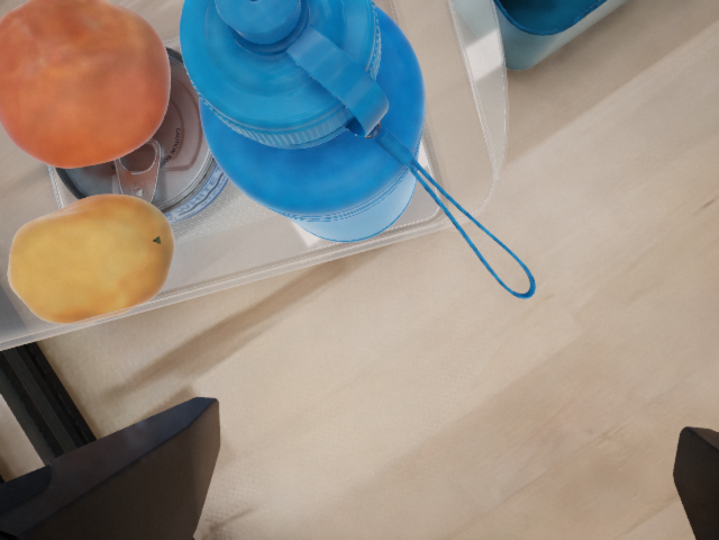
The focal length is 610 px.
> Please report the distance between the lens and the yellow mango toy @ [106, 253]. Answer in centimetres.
24.6 cm
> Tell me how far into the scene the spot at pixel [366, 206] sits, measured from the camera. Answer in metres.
0.203 m
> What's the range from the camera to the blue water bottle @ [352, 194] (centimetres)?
18.5 cm
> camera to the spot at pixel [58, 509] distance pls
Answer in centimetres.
6.5 cm
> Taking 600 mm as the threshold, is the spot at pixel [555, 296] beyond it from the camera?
no
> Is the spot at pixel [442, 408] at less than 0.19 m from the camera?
no
